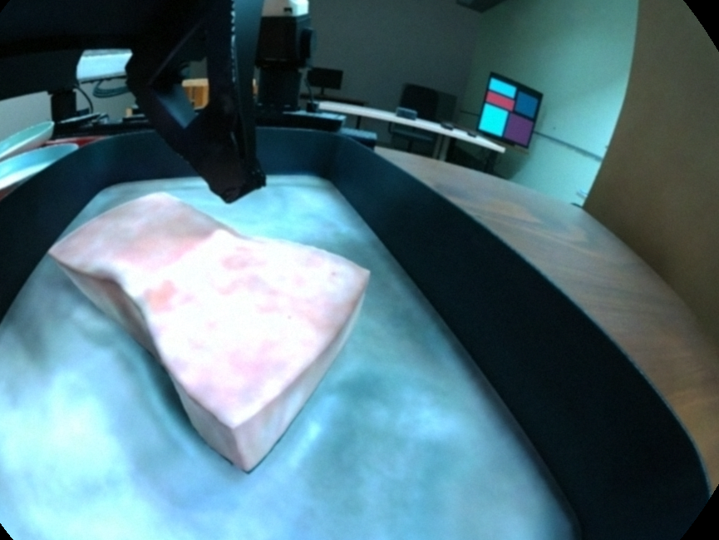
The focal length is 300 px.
1. Point column 120, row 318 vs point column 371, row 247, which is nearer the lens?
point column 120, row 318
2. Point column 276, row 153 vs point column 540, row 405, which is nearer the lens?
point column 540, row 405
3. Point column 222, row 502 vs point column 332, row 364, which is nearer the lens?
point column 222, row 502
4. Give me the direct distance from point column 222, row 502 to point column 540, row 405. [cm] Roughly is fine.
8 centimetres
5. how far is point column 276, row 153 from point column 332, row 364 in real life
[cm] Roughly is fine.
17 centimetres
6. distance from camera to point column 292, row 7? [cm] Roughly is fine.
24 centimetres
7. need distance point column 371, row 247 to point column 120, row 318
[cm] Roughly is fine.
11 centimetres
